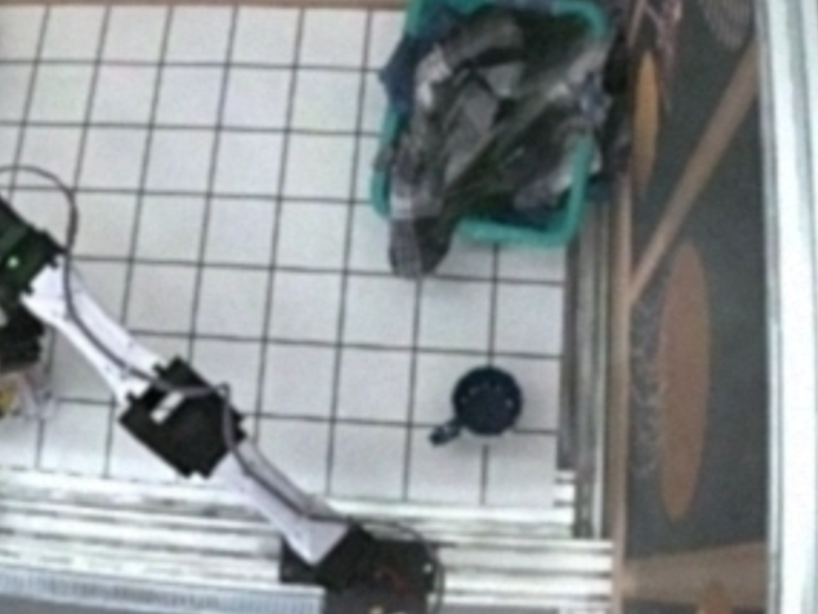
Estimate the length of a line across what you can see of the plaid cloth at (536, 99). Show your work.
Actual size ≈ 35.0 cm
Endpoints: (393, 172), (628, 54)
Apparent size = √((628 - 393)² + (172 - 54)²) = 263 px
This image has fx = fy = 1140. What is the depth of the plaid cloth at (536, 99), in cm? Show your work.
Distance from the camera = focal length × actual size / apparent size = 1140 × 35.0 / 263 = 151.7 cm
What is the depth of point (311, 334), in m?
1.491
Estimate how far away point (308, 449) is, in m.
1.452
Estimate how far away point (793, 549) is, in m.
0.512
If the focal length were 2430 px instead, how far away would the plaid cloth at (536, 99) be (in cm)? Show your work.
Distance from the camera = focal length × actual size / apparent size = 2430 × 35.0 / 263 = 323.4 cm
